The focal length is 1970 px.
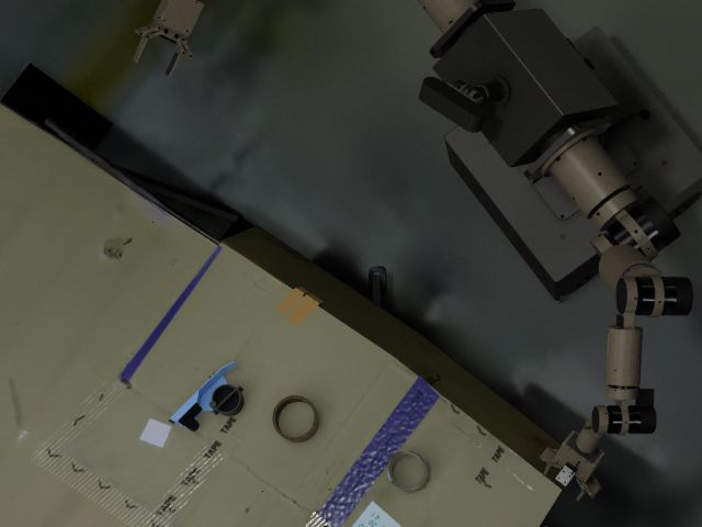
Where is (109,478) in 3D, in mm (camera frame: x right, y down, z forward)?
(-543, 482, 4429)

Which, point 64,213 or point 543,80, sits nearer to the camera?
point 543,80

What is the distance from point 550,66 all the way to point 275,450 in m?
1.043

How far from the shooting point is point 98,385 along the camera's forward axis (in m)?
4.482

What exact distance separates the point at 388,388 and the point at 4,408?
881mm

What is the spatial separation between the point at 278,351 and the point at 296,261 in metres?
0.279

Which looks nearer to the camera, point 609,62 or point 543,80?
point 543,80

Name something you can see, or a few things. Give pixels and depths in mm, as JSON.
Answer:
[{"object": "brown tape roll", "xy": [293, 397], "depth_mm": 4369}, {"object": "blue tape dispenser", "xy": [230, 399], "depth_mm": 4409}]

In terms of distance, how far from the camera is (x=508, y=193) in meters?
5.121

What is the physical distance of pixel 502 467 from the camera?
4.324 metres

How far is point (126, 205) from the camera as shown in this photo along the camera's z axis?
4.574 meters

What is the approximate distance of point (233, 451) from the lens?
14.460 ft

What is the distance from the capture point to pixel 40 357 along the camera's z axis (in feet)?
14.811

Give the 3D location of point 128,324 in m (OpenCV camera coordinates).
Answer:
(-0.508, 0.139, 4.506)

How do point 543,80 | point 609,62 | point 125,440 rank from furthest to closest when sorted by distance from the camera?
point 609,62, point 125,440, point 543,80

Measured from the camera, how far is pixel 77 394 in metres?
4.483

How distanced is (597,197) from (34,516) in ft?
4.742

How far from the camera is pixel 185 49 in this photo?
4.417m
